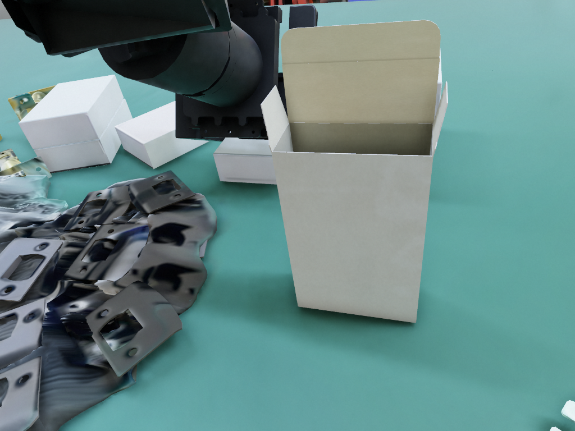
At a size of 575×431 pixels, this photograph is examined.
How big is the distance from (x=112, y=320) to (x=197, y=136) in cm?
16.3

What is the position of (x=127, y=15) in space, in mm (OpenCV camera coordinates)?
(-61, -76, 157)

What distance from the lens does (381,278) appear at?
0.221 metres

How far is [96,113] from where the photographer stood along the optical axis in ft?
1.406

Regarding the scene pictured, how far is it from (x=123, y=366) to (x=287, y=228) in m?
0.117

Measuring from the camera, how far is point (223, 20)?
18.4 cm

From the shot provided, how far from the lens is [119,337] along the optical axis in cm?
24.7

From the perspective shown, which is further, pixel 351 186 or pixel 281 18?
pixel 281 18

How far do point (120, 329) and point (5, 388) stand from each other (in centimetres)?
6.2

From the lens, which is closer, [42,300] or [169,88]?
[169,88]

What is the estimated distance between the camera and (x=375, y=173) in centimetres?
18.1

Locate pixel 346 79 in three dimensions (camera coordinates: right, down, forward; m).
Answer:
(0.027, -0.063, 0.190)

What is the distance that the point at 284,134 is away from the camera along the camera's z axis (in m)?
0.205

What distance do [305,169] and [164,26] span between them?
8.2 centimetres

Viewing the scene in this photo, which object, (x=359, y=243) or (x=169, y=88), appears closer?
(x=359, y=243)

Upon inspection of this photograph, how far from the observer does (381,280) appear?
22.2 centimetres

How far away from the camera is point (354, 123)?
0.202 metres
